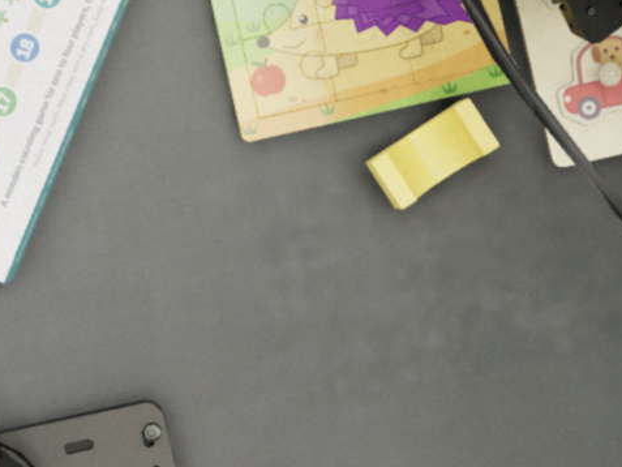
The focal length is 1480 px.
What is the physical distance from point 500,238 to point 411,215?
1.85 inches

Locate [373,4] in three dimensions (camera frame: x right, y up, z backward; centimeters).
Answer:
(3.2, 11.6, -75.0)

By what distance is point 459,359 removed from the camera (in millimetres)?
764

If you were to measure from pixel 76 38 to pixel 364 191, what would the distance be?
0.543ft

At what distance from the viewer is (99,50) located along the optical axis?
715 mm

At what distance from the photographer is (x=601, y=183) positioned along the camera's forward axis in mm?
594

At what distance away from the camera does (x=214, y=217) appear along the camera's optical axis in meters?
0.76

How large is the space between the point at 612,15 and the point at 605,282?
7.19 inches

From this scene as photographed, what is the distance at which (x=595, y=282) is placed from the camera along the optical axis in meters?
0.77

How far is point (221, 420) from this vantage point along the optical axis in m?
0.76

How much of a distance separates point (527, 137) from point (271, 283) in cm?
15.1

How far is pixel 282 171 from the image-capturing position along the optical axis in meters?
0.76

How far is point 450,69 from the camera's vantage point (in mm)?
754

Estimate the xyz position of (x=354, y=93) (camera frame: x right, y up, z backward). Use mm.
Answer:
(22, 71, -751)

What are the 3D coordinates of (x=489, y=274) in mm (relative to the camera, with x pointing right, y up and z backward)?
(91, -21, -764)

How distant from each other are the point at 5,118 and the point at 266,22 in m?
0.14

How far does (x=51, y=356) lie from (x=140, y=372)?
4.6 centimetres

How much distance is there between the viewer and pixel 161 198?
0.75 m
